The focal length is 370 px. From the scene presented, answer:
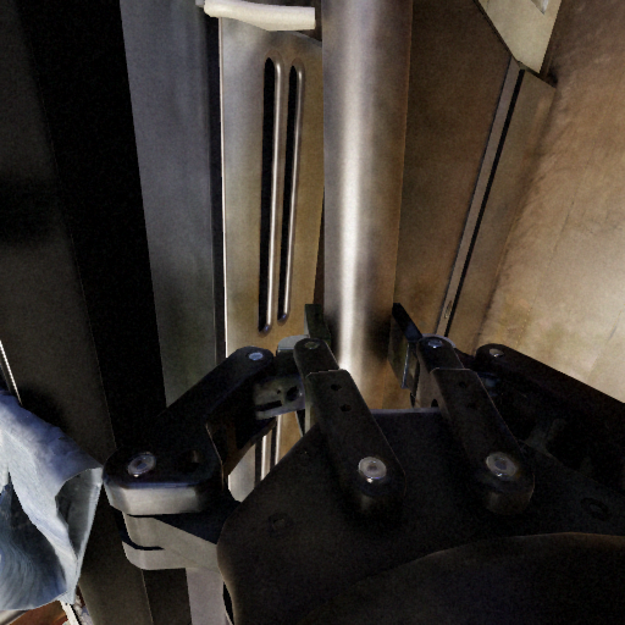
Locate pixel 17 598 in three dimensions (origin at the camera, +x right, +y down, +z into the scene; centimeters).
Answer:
(-17.8, 17.3, 22.4)

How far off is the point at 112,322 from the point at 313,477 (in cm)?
23.3

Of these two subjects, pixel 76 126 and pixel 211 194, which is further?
pixel 76 126

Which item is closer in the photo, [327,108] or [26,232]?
[327,108]

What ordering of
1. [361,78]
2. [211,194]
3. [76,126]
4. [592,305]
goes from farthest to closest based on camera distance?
1. [592,305]
2. [76,126]
3. [211,194]
4. [361,78]

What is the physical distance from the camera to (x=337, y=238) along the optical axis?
12.8cm

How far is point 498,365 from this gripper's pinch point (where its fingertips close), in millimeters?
69

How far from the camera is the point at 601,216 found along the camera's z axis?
72.5 centimetres

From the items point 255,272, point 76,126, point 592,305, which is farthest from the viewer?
point 592,305

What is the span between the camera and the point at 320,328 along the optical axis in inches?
5.55

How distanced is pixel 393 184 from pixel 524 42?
0.610 m

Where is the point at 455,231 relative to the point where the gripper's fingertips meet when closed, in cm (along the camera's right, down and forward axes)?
(18.2, -11.7, 34.6)

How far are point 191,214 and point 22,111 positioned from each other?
0.265 ft

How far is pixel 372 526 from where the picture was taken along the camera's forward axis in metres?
0.068

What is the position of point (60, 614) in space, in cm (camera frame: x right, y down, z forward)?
(-60.6, 72.6, 89.1)

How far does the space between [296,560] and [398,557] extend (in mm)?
17

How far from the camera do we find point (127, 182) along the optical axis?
0.772 feet

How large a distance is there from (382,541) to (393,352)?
9.4 centimetres

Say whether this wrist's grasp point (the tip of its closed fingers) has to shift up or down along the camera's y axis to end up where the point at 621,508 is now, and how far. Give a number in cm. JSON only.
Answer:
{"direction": "down", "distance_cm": 3.4}

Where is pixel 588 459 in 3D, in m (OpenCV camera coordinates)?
(0.069, 0.037, 0.093)

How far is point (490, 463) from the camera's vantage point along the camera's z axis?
74mm

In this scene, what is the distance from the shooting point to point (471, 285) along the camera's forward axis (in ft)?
2.436

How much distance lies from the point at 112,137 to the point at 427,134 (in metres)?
0.229

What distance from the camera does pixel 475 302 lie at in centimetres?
81.3

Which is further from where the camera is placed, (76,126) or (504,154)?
(504,154)

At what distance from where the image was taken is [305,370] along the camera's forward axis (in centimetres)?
10.9

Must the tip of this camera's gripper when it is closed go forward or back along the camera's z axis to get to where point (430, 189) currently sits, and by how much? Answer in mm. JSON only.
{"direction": "forward", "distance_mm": 181}
